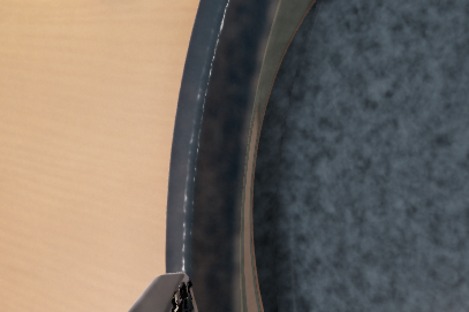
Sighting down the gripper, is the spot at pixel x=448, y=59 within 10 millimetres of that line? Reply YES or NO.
NO

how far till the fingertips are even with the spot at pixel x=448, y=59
81 millimetres

